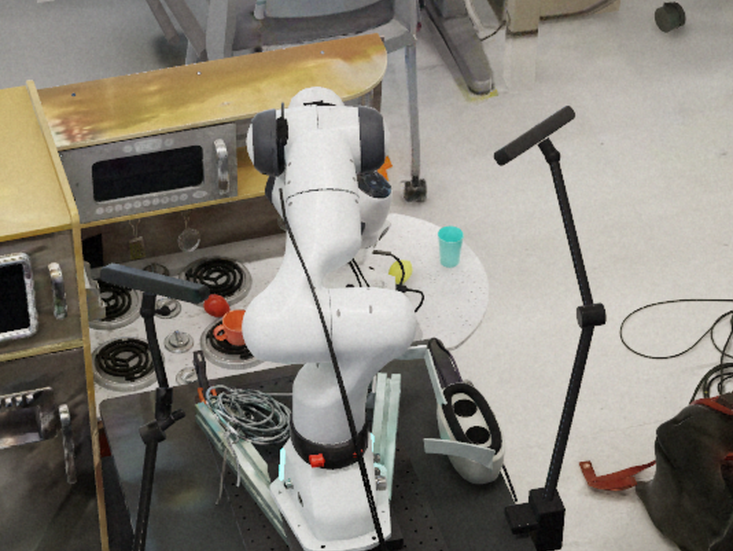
Say the depth of the appliance door at pixel (18, 278).
Answer: 4.00 m
Depth estimate for the headset at pixel (461, 434), please.
Answer: 3.92 m
What's the camera depth reading for the microwave door at pixel (102, 176)?
Answer: 4.21 m
Work out which of the bag at pixel (687, 480) and the grey cable at pixel (264, 400) is closer to the camera.
Answer: the grey cable
For this image, determine the depth of pixel (8, 480).
Answer: 4.29 m
Please tell me whether pixel (490, 448) or the teal cup at pixel (449, 260) is farther from the camera.
Answer: the teal cup at pixel (449, 260)
Tell me if pixel (279, 463) is beyond 7 m from the camera. Answer yes or no.
Answer: no
Answer this for the image: pixel (621, 422) closer to the camera than pixel (22, 463)? Answer yes or no.
Answer: no
